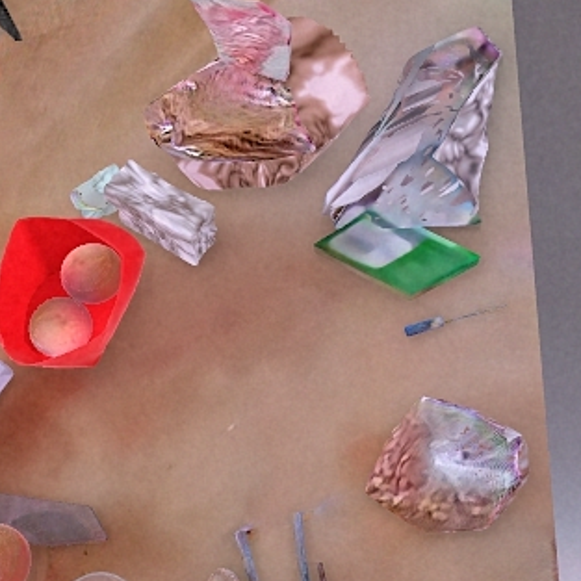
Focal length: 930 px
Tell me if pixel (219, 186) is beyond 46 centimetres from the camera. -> yes
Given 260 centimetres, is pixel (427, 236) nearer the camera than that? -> yes
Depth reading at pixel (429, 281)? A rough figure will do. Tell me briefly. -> In camera coordinates, pixel (429, 281) has a depth of 105 centimetres.
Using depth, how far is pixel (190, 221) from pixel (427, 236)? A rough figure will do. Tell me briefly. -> The distance from pixel (190, 221) to pixel (427, 236) is 27 centimetres.
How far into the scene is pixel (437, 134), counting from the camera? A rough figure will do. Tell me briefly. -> The camera is separated from pixel (437, 134) by 113 centimetres.
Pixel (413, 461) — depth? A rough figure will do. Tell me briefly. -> In camera coordinates, pixel (413, 461) has a depth of 95 centimetres.
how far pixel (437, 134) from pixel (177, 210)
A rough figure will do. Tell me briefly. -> Pixel (437, 134) and pixel (177, 210) sit about 34 centimetres from each other.
